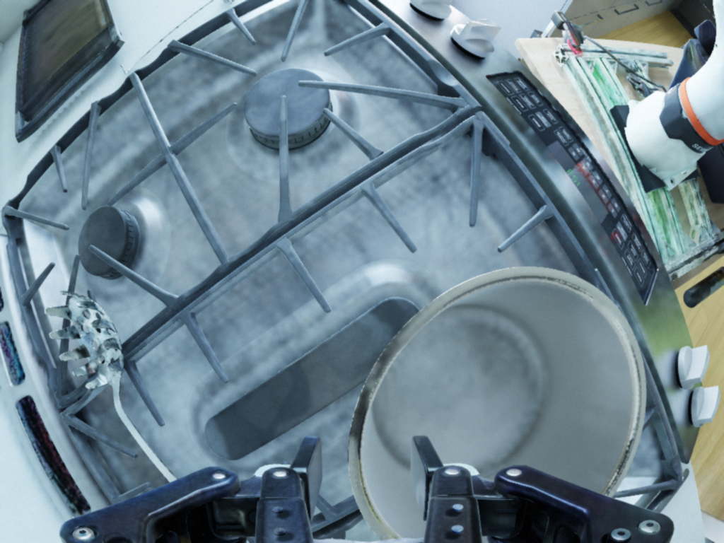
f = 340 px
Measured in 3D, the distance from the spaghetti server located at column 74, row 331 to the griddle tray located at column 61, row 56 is 18.3 inches.
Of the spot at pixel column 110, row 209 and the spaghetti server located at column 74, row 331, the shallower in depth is the spaghetti server located at column 74, row 331.
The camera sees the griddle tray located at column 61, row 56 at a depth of 12.3 inches.
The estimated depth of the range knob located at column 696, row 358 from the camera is 9.8 inches.
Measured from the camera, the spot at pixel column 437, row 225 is 13.1 inches away.
